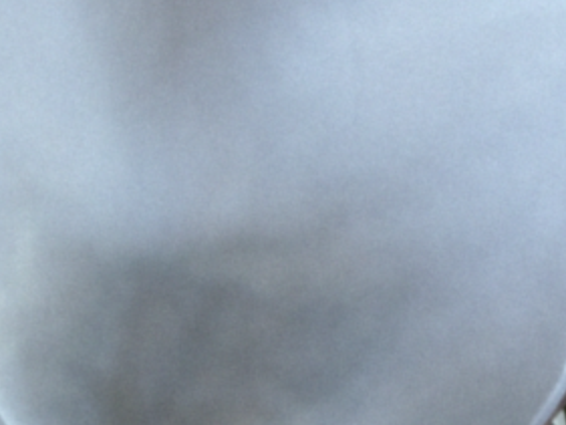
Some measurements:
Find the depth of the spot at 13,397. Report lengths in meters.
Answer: ~0.104 meters.
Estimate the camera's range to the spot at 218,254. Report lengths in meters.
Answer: ~0.096 meters.
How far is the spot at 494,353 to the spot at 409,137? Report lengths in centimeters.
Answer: ~2.9 centimeters.
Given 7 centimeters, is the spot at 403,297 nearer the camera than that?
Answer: No.
